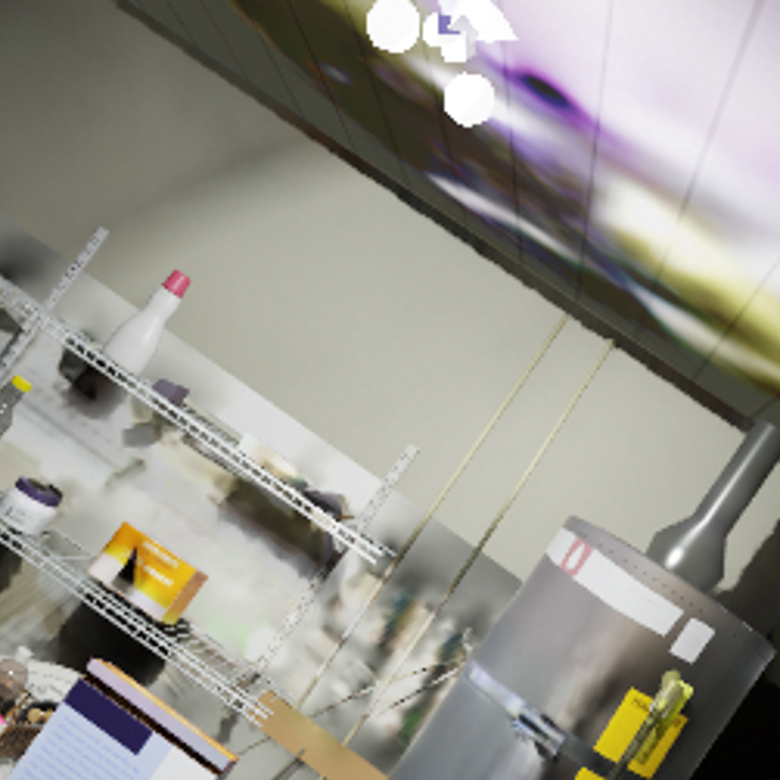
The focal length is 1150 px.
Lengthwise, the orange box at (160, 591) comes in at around 0.7 feet.
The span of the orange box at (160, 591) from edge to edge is 0.4 feet.
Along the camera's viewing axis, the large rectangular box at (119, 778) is 6.0 feet out.
